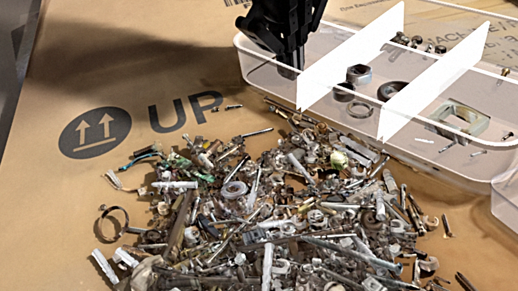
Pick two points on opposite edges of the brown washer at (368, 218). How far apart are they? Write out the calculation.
Actual size ≈ 1.7 cm
Edge pixels: (363, 211), (377, 230)
Apparent size = √((377 − 363)² + (230 − 211)²) = 24 px
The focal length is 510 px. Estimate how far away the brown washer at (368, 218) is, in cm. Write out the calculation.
Distance = focal length × actual size / apparent size = 510 × 1.7 / 24 = 36.1 cm
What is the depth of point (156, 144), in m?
0.486
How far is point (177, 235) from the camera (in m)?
0.391
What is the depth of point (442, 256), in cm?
36.2
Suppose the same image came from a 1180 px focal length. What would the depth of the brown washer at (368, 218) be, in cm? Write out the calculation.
Distance = focal length × actual size / apparent size = 1180 × 1.7 / 24 = 83.6 cm
